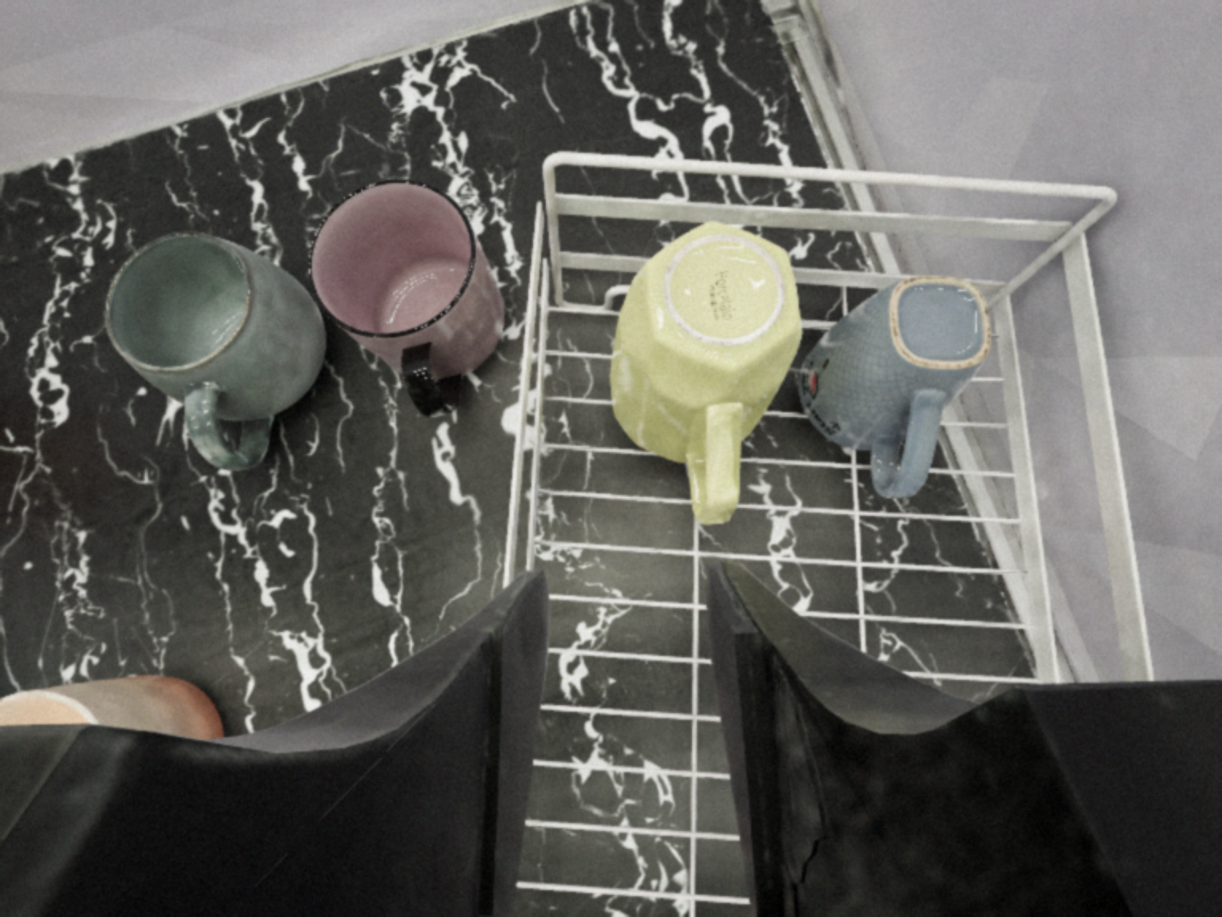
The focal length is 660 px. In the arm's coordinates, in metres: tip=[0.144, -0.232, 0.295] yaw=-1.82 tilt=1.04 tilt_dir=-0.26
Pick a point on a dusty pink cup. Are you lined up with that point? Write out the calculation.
Dusty pink cup: at (435, 285)
Spot straight below the gripper: (647, 580)
Offset right in the picture ≈ -0.129 m
Offset up in the picture ≈ 0.189 m
Picture right, in the arm's axes = (cos(yaw), sin(yaw)) = (cos(-1.82), sin(-1.82)) = (-0.247, -0.969)
Picture up, in the arm's axes = (-sin(yaw), cos(yaw)) = (0.969, -0.247)
Move = offset right × picture right + offset up × picture up = -0.129 × (-0.247, -0.969) + 0.189 × (0.969, -0.247) = (0.215, 0.078) m
New position = tip + move = (0.144, -0.232) + (0.215, 0.078) = (0.359, -0.154) m
Length of the move = √(0.215² + 0.078²) = 0.229 m
Lined up (within 0.02 m)? 0.229 ≥ 0.02, so no
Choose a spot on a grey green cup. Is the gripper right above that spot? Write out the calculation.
Grey green cup: at (190, 304)
Spot straight below the gripper: (647, 580)
Offset right in the picture ≈ -0.274 m
Offset up in the picture ≈ 0.174 m
Picture right, in the arm's axes = (cos(yaw), sin(yaw)) = (cos(-1.82), sin(-1.82)) = (-0.247, -0.969)
Picture up, in the arm's axes = (-sin(yaw), cos(yaw)) = (0.969, -0.247)
Move = offset right × picture right + offset up × picture up = -0.274 × (-0.247, -0.969) + 0.174 × (0.969, -0.247) = (0.236, 0.223) m
New position = tip + move = (0.144, -0.232) + (0.236, 0.223) = (0.380, -0.009) m
Length of the move = √(0.236² + 0.223²) = 0.325 m
Lined up (within 0.02 m)? 0.325 ≥ 0.02, so no
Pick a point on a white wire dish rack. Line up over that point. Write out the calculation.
White wire dish rack: at (1122, 572)
Spot straight below the gripper: (647, 580)
Offset right in the picture ≈ 0.204 m
Offset up in the picture ≈ -0.005 m
Picture right, in the arm's axes = (cos(yaw), sin(yaw)) = (cos(-1.82), sin(-1.82)) = (-0.247, -0.969)
Picture up, in the arm's axes = (-sin(yaw), cos(yaw)) = (0.969, -0.247)
Move = offset right × picture right + offset up × picture up = 0.204 × (-0.247, -0.969) + (-0.005) × (0.969, -0.247) = (-0.055, -0.196) m
New position = tip + move = (0.144, -0.232) + (-0.055, -0.196) = (0.089, -0.428) m
Length of the move = √((-0.055)² + (-0.196)²) = 0.204 m
Lined up already (within 0.02 m)? 0.204 ≥ 0.02, so no
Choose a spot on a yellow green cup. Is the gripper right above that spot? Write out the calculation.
Yellow green cup: at (727, 335)
Spot straight below the gripper: (647, 580)
Offset right in the picture ≈ 0.036 m
Offset up in the picture ≈ 0.086 m
Picture right, in the arm's axes = (cos(yaw), sin(yaw)) = (cos(-1.82), sin(-1.82)) = (-0.247, -0.969)
Picture up, in the arm's axes = (-sin(yaw), cos(yaw)) = (0.969, -0.247)
Move = offset right × picture right + offset up × picture up = 0.036 × (-0.247, -0.969) + 0.086 × (0.969, -0.247) = (0.074, -0.056) m
New position = tip + move = (0.144, -0.232) + (0.074, -0.056) = (0.218, -0.288) m
Length of the move = √(0.074² + (-0.056)²) = 0.093 m
Lined up (within 0.02 m)? 0.093 ≥ 0.02, so no
